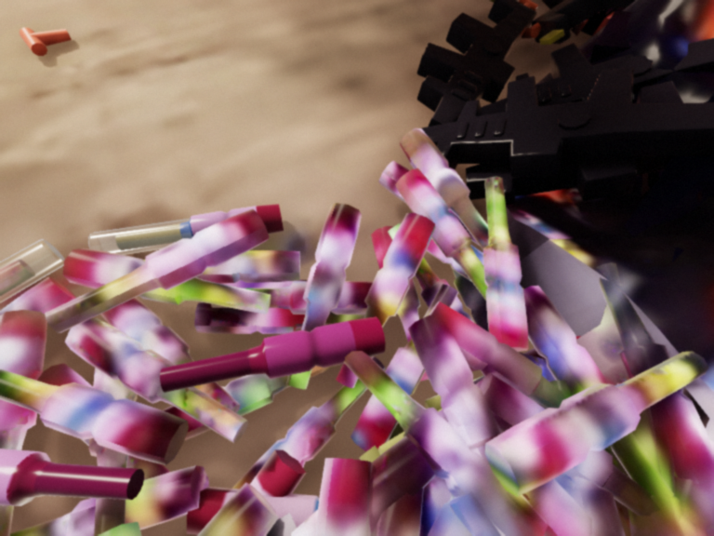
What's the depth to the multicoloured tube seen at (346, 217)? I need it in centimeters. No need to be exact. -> approx. 11 cm
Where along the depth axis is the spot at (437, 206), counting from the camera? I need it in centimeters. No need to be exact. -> approx. 12 cm
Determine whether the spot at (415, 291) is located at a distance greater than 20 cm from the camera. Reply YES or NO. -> NO
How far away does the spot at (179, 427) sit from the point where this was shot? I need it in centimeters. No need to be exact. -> approx. 9 cm
